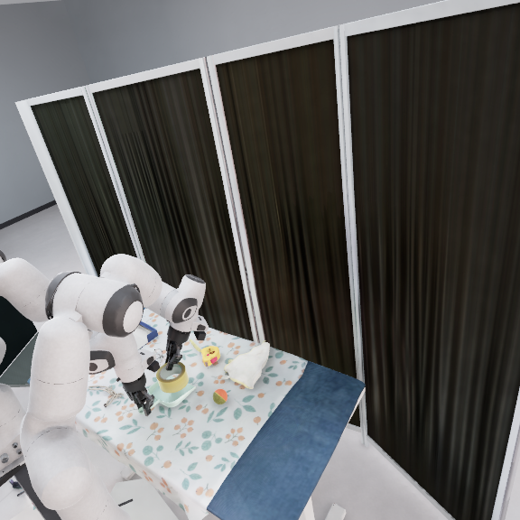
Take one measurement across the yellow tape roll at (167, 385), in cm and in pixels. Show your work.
Physical size ≈ 9.9 cm
Edges: (158, 382), (186, 372)
Size in pixels = √((186 - 158)² + (382 - 372)²) = 30 px
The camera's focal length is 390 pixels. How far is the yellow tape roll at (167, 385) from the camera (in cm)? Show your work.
Depth = focal length · physical size / size in pixels = 390 · 9.9 / 30 = 128.7 cm
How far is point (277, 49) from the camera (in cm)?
117.8
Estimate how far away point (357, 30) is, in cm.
101.0
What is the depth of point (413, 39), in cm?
89.7
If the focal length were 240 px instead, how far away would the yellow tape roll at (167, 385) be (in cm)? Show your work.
Depth = focal length · physical size / size in pixels = 240 · 9.9 / 30 = 79.2 cm
